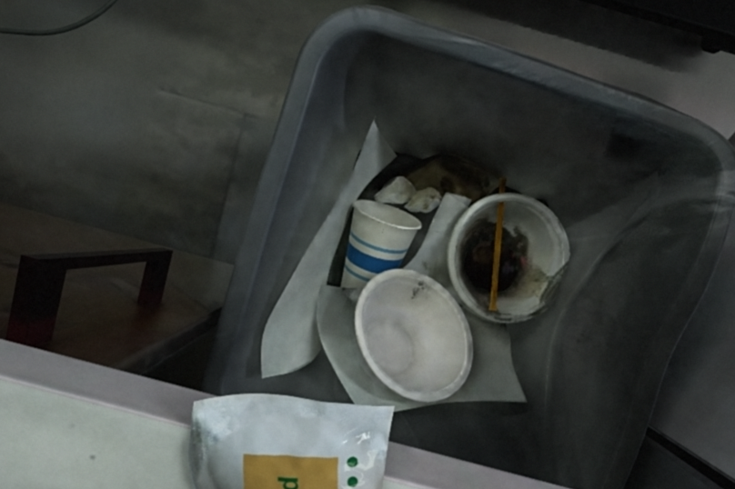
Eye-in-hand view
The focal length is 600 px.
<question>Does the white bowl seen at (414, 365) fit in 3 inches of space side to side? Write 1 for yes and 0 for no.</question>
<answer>0</answer>
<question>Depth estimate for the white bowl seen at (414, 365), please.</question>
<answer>28.1 inches</answer>
